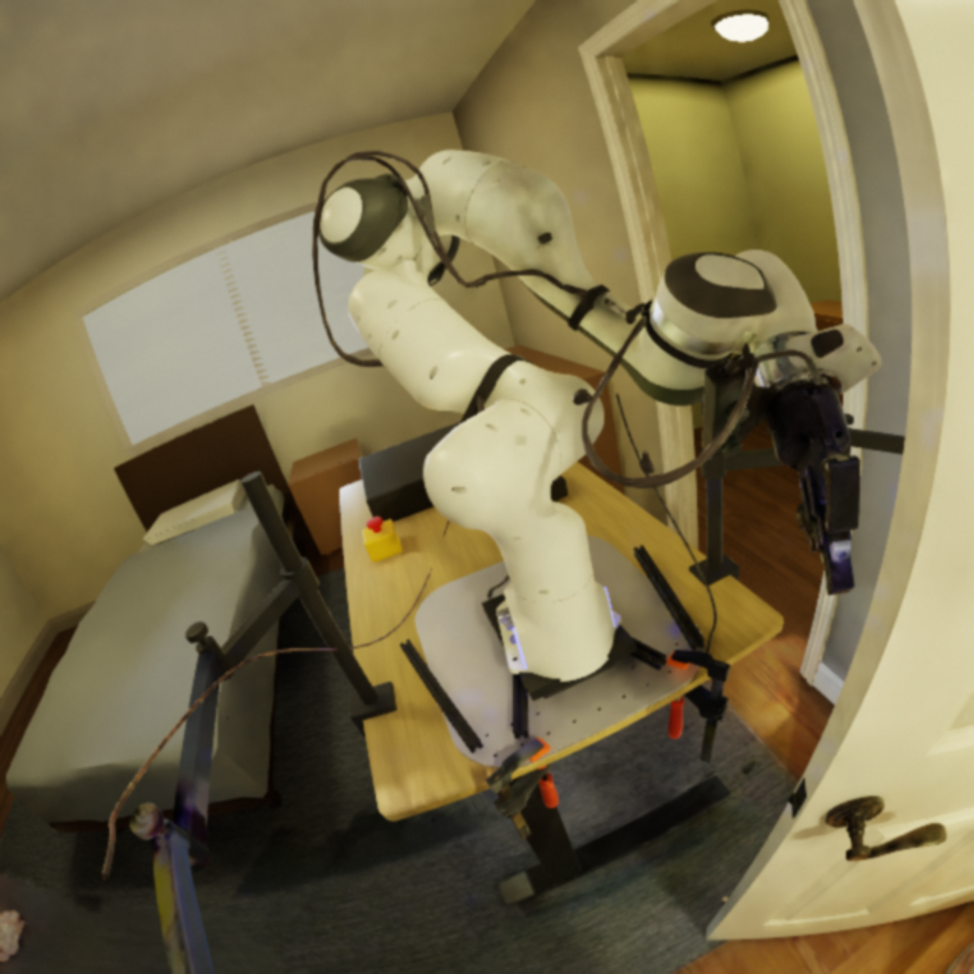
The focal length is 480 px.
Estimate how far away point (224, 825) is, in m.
1.29
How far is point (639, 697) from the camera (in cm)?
62.2
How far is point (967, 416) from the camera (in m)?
0.14
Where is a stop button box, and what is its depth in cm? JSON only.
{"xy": [382, 539], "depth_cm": 111.5}
